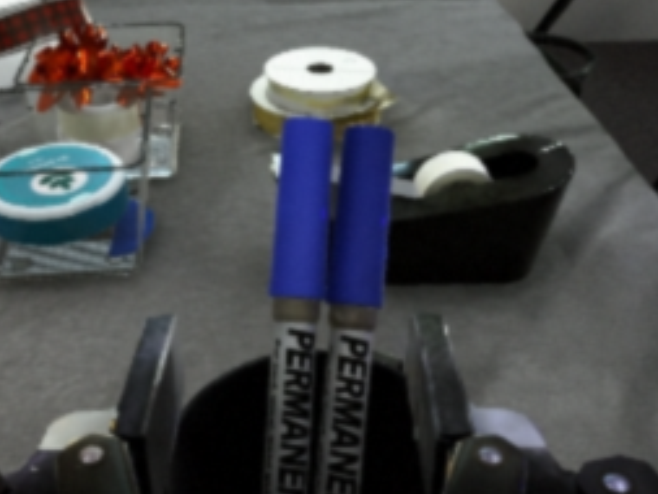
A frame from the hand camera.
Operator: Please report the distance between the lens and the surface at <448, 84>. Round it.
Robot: 66 cm
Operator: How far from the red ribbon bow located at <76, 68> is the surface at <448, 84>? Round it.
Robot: 31 cm
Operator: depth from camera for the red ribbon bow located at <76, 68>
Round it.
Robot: 47 cm
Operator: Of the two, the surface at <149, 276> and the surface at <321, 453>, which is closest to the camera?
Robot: The surface at <321, 453>
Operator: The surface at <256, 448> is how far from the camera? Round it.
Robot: 25 cm
